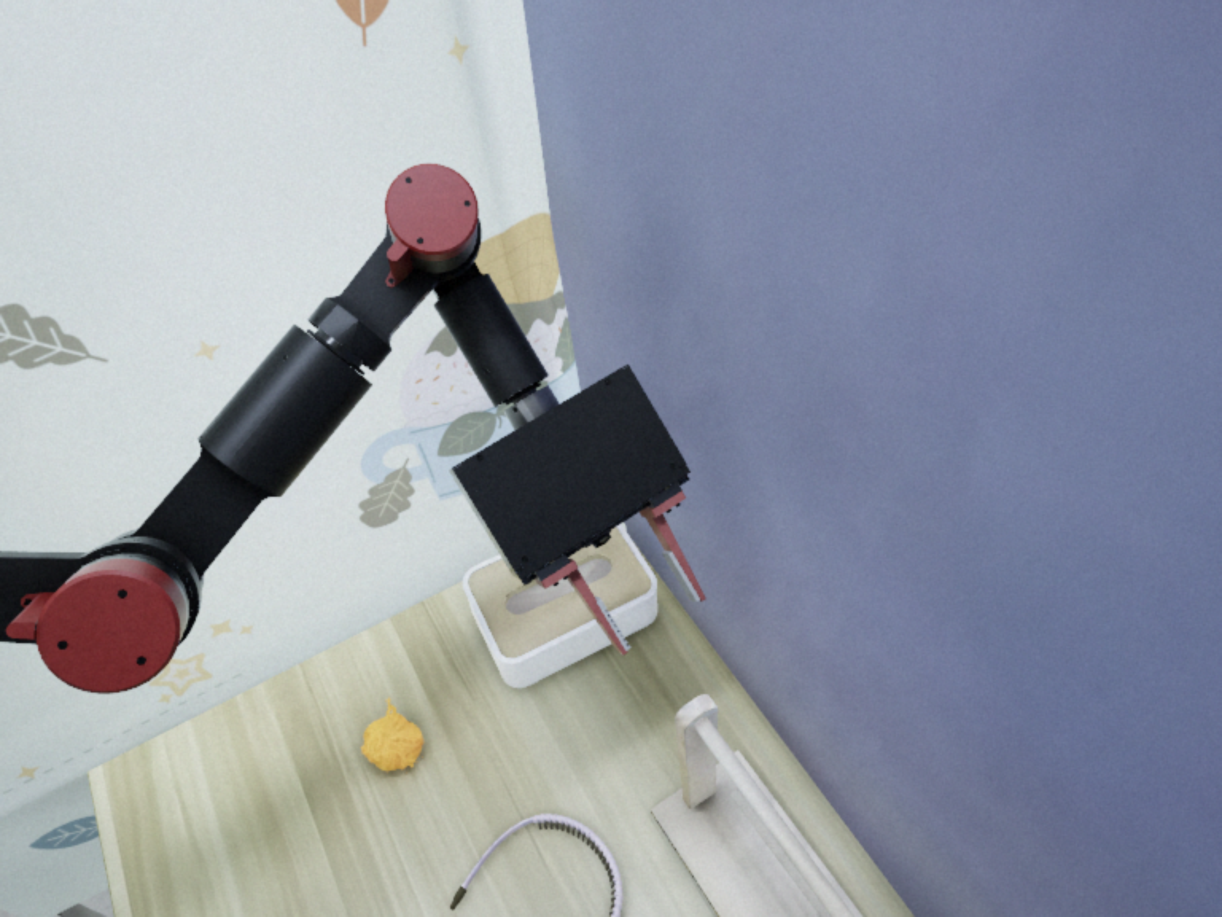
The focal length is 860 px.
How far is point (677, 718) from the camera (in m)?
0.605
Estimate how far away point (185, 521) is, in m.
0.515
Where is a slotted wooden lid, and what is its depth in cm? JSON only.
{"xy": [489, 599], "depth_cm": 89.4}
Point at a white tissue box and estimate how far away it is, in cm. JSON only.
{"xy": [567, 651], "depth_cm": 87.9}
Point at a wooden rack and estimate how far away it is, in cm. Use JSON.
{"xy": [766, 879], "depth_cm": 75.3}
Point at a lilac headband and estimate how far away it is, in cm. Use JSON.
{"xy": [599, 841], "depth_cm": 77.4}
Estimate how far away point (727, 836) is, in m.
0.777
